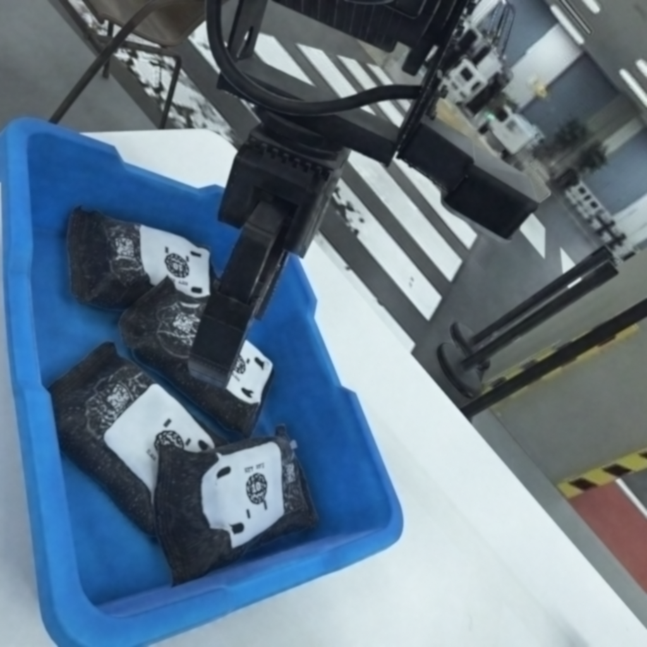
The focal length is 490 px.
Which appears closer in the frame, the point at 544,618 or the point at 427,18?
the point at 427,18

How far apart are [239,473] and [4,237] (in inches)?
7.47

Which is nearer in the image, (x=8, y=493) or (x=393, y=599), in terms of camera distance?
(x=8, y=493)

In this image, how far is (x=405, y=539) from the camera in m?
0.461

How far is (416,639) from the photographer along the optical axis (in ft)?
1.320

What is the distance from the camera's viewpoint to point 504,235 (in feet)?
0.859

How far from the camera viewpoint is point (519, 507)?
644mm

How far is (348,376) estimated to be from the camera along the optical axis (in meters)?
0.548

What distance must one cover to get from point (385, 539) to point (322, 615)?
85mm

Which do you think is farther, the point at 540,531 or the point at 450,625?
the point at 540,531

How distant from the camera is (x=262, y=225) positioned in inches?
10.09

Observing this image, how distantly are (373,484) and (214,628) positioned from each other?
0.450 feet

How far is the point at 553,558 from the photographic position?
62.8 cm

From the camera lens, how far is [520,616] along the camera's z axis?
514 millimetres

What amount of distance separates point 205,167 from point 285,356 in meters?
0.292

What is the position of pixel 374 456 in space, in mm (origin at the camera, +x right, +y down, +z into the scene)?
(38, 99, 368)

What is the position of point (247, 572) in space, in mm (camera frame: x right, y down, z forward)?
(-41, 135, 269)
